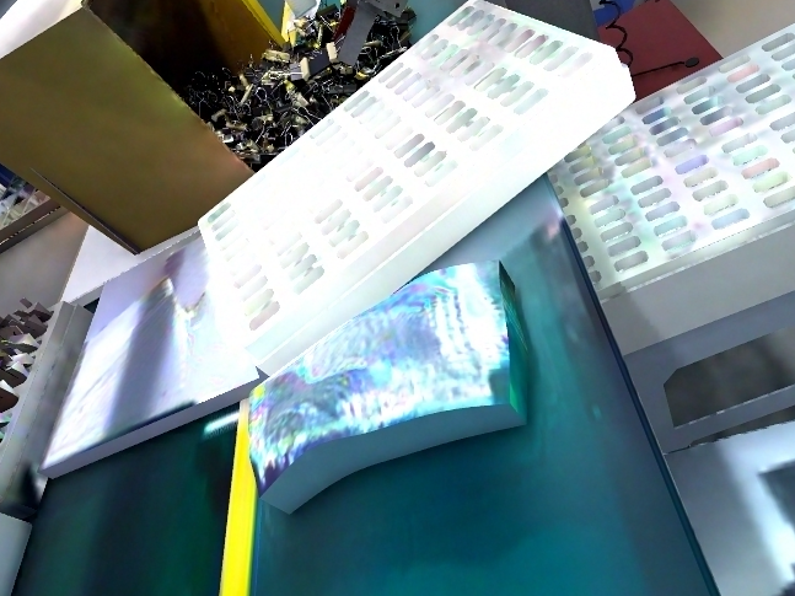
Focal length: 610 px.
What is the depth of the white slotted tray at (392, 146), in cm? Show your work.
Physical size ≈ 48.1 cm
Edges: (228, 308), (572, 33)
Size in the image = √((572 − 228)² + (308 − 33)²) = 440 px
Distance = focal length × physical size / size in the image = 610 × 48.1 / 440 = 66.7 cm
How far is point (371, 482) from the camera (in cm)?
53.0
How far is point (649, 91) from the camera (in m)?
1.307
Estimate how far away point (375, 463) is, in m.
0.538
